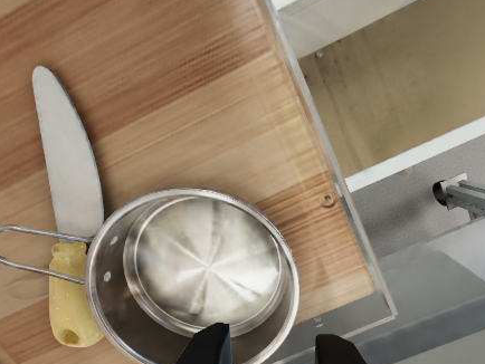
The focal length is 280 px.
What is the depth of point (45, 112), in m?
0.126
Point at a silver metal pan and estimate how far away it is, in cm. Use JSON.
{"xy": [172, 247], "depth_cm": 14.8}
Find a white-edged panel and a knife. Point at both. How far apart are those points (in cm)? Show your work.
White-edged panel: at (460, 134), depth ~ 20.9 cm
Knife: at (75, 157), depth ~ 13.0 cm
Difference in the image plane ~ 23.4 cm
Depth difference = 20.9 - 13.0 = 7.9 cm
Total distance = sqrt(difference in the image plane**2 + depth difference**2) = sqrt(23.4**2 + 7.9**2) = 24.7 cm
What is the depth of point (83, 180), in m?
0.132
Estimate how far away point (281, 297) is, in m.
0.154
